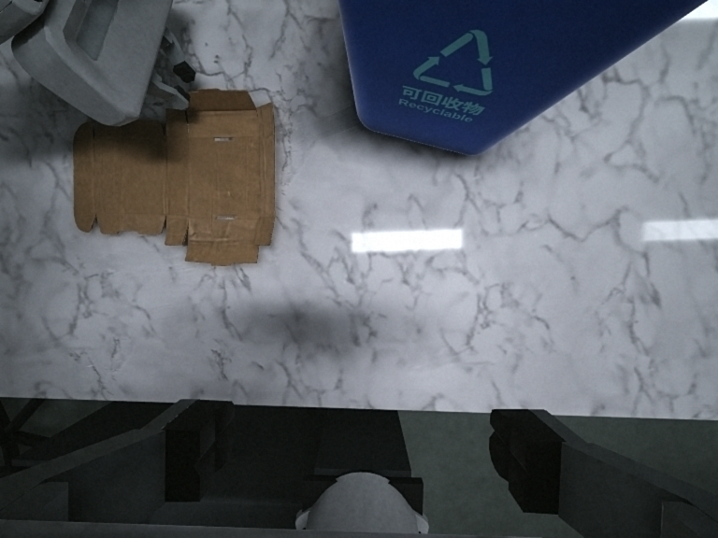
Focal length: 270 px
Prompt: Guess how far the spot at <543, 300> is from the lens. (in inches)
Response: 14.6 inches

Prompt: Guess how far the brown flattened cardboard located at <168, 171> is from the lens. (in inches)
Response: 14.3 inches

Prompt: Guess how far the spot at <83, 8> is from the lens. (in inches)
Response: 8.8 inches

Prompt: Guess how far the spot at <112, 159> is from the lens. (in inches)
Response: 14.3 inches

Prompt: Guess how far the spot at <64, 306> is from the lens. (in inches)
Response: 14.9 inches

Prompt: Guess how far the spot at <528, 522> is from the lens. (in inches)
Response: 45.3 inches

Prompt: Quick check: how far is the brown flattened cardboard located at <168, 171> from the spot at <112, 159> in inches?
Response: 3.0 inches

